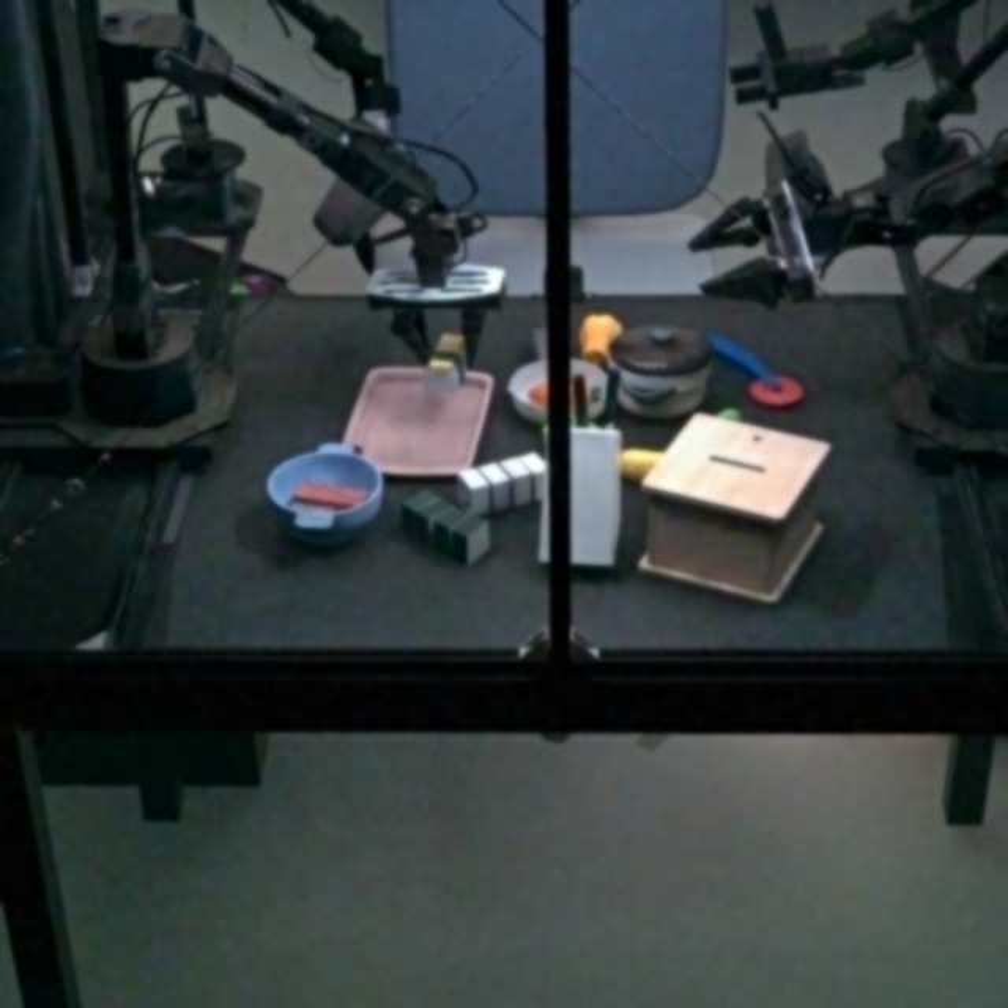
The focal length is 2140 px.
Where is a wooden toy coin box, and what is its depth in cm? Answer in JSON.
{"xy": [717, 501], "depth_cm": 208.6}
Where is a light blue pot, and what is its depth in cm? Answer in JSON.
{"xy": [326, 463], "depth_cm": 228.2}
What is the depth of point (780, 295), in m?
2.221
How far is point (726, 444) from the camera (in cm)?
217.1
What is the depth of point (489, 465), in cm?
227.9
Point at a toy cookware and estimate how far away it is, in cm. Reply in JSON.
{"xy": [678, 345], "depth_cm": 241.4}
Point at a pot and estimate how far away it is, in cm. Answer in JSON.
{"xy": [659, 392], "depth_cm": 237.6}
